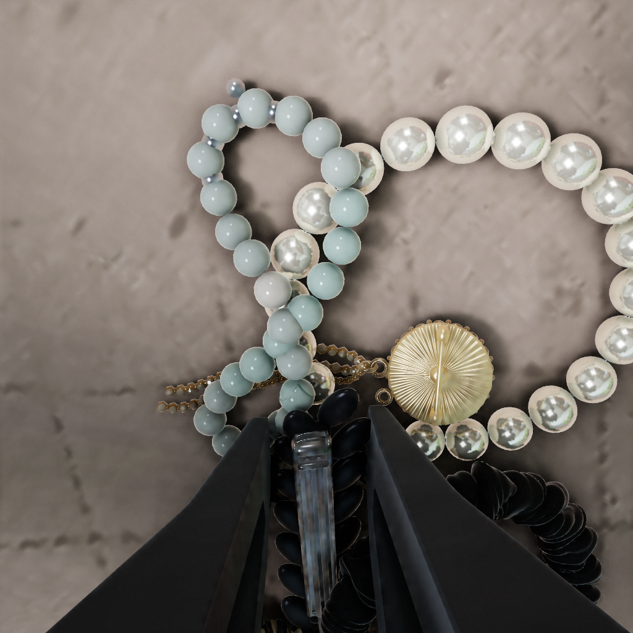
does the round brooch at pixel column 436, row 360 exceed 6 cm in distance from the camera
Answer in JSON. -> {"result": true}
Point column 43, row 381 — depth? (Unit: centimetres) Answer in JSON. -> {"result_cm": 11.8}
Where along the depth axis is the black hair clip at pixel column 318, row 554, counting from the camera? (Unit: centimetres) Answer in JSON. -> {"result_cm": 11.9}
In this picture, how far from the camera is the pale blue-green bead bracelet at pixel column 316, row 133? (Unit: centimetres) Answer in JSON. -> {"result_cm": 9.3}
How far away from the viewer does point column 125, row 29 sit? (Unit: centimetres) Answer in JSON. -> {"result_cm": 9.8}
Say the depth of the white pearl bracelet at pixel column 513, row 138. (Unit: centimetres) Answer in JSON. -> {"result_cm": 9.6}
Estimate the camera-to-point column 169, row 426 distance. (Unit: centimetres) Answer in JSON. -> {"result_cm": 12.1}
